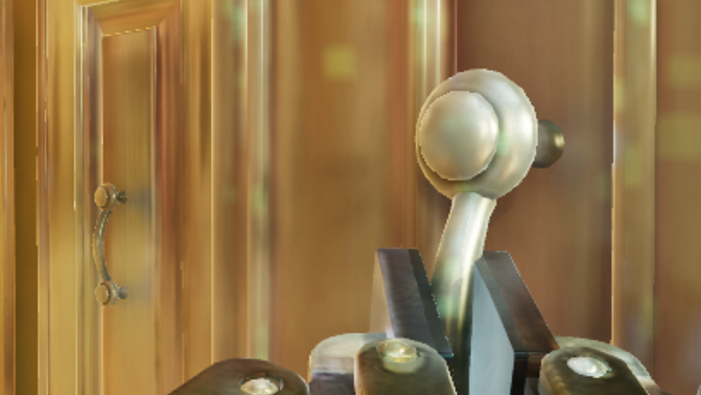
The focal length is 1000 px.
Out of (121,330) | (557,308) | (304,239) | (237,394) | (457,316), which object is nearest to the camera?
(237,394)

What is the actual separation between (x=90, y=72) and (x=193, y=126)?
0.477ft

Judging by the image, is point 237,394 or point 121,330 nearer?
point 237,394

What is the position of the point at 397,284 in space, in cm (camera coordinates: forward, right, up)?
(15.4, 0.7, -1.3)

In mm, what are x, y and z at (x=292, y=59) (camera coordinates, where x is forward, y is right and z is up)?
(213, -12, 29)

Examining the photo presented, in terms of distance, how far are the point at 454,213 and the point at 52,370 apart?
755 mm

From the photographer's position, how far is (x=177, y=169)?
0.77 m

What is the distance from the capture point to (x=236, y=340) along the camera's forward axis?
0.22m

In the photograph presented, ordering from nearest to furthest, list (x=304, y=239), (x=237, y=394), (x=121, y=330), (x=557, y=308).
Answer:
(x=237, y=394) → (x=557, y=308) → (x=304, y=239) → (x=121, y=330)

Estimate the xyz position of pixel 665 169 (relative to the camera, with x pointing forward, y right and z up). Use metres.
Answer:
(0.165, 0.051, 0.005)

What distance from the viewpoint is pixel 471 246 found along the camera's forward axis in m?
0.16

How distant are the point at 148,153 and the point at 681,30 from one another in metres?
0.65

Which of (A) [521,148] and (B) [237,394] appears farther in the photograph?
(A) [521,148]

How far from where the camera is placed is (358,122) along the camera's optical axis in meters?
0.20

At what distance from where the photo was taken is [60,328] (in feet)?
2.77

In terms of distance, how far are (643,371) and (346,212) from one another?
0.260ft

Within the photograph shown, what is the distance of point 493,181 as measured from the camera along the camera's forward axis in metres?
0.16

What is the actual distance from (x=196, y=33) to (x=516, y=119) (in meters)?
0.61

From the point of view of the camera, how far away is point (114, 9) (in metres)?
0.82

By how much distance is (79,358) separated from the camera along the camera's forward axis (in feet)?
2.73

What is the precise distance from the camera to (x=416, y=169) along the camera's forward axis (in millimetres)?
193

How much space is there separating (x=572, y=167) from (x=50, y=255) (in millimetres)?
736

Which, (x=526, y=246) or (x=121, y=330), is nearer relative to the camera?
(x=526, y=246)
